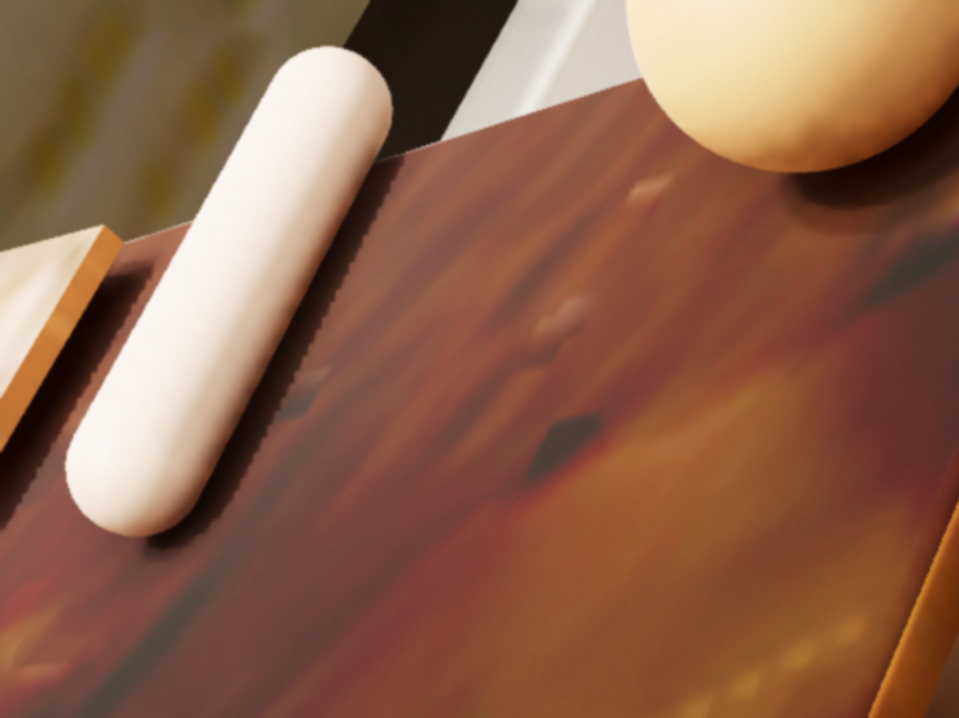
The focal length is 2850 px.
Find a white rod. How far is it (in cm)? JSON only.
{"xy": [254, 283], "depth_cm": 44.3}
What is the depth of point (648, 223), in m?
0.401
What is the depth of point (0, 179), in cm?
68.0
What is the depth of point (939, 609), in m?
0.311
